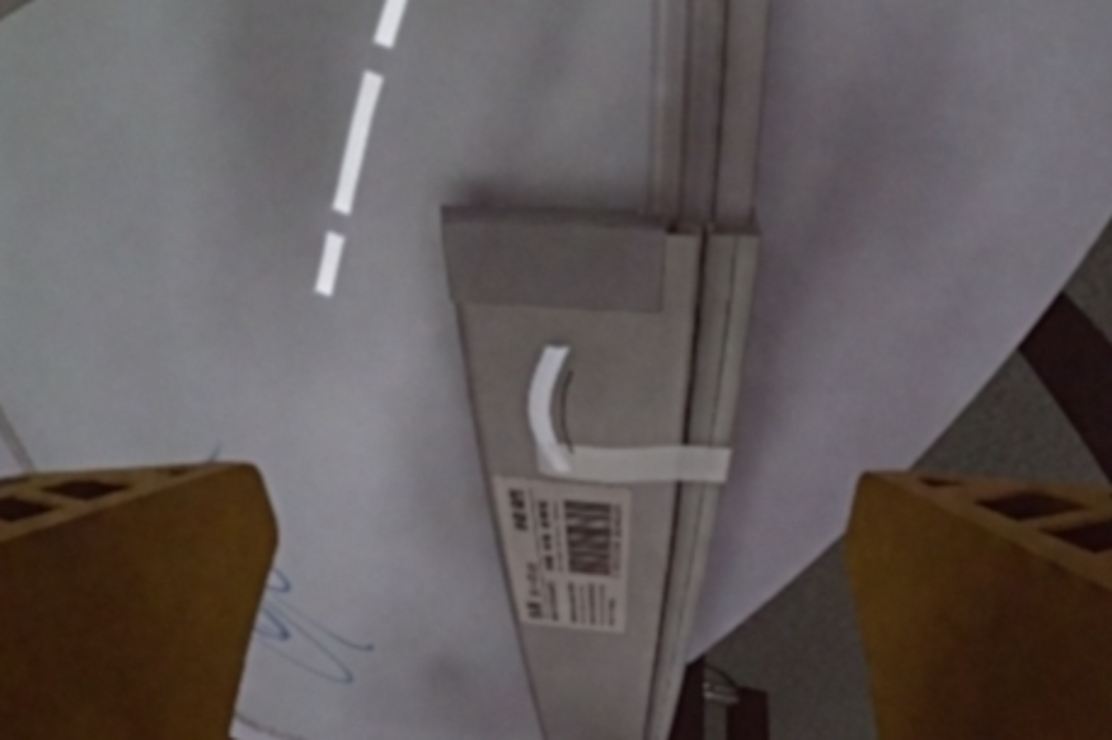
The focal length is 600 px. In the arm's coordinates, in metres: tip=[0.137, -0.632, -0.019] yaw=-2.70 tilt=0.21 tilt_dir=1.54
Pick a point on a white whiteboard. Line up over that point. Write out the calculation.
White whiteboard: at (411, 268)
Where the gripper would land: (580, 371)
Error right in the image ~ -0.033 m
Error up in the image ~ 0.015 m
Image right, in the arm's axes = (cos(yaw), sin(yaw)) = (cos(-2.70), sin(-2.70)) = (-0.904, -0.427)
Image up, in the arm's axes = (-sin(yaw), cos(yaw)) = (0.427, -0.904)
Move = error right * image right + error up * image up = -0.033 * (-0.904, -0.427) + 0.015 * (0.427, -0.904) = (0.036, 0.001) m
New position = tip + move = (0.137, -0.632) + (0.036, 0.001) = (0.173, -0.631) m
Distance to move = sqrt(0.036**2 + 0.001**2) = 0.036 m
Lined up already (within 0.02 m)? 0.036 >= 0.02, so no
